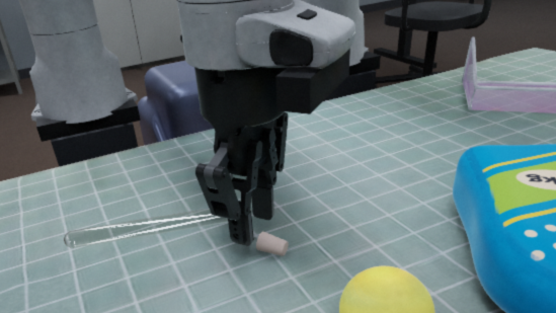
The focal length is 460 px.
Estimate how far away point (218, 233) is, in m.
0.496
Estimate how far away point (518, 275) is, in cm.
32.5
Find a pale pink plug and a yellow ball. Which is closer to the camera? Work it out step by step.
Pale pink plug: at (274, 244), depth ≈ 44.7 cm
Yellow ball: at (367, 304), depth ≈ 31.2 cm
Comparison: 31.2 < 44.7
Closer: yellow ball
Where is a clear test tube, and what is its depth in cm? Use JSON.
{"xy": [200, 215], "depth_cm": 49.8}
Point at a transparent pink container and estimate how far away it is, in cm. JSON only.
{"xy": [537, 99], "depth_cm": 66.6}
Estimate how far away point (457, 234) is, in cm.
45.7
